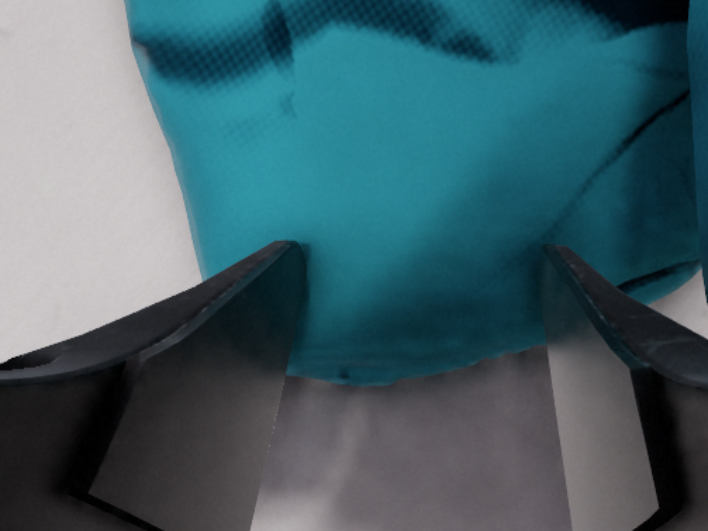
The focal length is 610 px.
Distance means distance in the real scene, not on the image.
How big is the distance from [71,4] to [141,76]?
0.026m

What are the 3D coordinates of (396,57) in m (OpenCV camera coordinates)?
(0.012, -0.053, 0.153)

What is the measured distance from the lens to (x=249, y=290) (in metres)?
0.120

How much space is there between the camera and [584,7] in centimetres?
14.4

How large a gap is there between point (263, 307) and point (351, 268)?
0.119ft

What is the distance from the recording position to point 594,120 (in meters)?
0.146

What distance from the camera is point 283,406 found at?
171mm

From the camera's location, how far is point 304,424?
171mm

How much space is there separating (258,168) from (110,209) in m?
0.043

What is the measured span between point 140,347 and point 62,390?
0.055ft

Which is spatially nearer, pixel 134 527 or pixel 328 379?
pixel 134 527

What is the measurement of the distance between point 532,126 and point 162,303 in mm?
96

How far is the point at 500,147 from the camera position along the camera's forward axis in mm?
151

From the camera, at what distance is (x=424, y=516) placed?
16.7cm

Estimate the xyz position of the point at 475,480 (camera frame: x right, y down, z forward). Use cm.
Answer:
(3.4, 5.8, 16.4)

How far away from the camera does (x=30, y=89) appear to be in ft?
0.580

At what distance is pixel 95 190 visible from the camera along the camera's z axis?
0.577ft

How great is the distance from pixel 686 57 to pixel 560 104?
33 mm

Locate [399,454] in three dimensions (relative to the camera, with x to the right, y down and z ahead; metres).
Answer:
(0.013, 0.050, 0.167)
